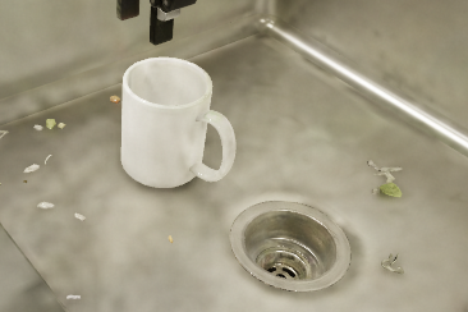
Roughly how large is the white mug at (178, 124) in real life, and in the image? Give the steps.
Actual span ≈ 12.4 cm
Edges: (178, 59), (178, 185)
Span in pixels = 185 − 59 = 126 px
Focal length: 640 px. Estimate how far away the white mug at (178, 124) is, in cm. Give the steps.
Depth = focal length × actual span / span in pixels = 640 × 12.4 / 126 = 63.0 cm
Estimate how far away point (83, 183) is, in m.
0.630
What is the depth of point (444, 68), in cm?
70.5
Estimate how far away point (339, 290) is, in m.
0.552
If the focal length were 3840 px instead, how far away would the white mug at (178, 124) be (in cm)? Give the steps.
Depth = focal length × actual span / span in pixels = 3840 × 12.4 / 126 = 377.9 cm
